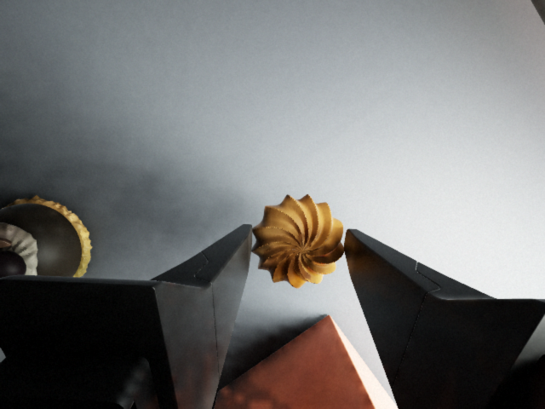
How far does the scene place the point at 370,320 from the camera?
3.33 inches

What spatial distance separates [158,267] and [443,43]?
9.57 inches

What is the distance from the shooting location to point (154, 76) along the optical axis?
0.15m

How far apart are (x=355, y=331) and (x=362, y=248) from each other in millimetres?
119

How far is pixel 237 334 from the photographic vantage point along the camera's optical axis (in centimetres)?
17.4

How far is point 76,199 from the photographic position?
16.0cm

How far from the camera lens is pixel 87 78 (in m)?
0.15

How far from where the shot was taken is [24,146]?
15.6 centimetres

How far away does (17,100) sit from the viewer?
6.01 inches

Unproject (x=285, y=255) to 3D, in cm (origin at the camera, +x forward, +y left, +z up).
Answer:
(10.2, -0.6, -2.1)

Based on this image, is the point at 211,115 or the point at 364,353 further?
the point at 364,353

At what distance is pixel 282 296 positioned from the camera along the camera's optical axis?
0.565ft

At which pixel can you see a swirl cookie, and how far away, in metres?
(292, 257), 0.102 metres

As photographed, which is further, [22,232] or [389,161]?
[389,161]

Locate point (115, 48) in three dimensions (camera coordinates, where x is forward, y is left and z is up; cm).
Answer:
(15.2, 9.9, 9.8)

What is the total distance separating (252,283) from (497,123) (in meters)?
0.20

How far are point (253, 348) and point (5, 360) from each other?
16.0 centimetres

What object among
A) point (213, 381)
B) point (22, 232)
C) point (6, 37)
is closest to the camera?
point (213, 381)
